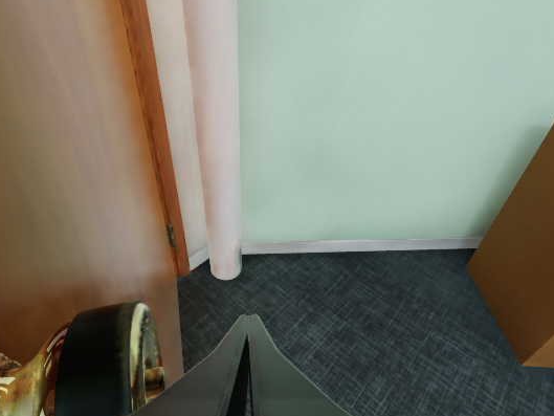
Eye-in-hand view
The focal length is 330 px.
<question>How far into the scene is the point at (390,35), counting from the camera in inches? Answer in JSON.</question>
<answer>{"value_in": 37.3}</answer>
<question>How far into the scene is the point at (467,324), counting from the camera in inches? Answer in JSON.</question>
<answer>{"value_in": 48.0}</answer>
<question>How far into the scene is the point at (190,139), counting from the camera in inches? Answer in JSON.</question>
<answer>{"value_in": 40.9}</answer>
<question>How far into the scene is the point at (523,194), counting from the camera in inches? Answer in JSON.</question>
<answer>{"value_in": 45.3}</answer>
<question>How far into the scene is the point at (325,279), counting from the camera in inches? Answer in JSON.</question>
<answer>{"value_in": 52.7}</answer>
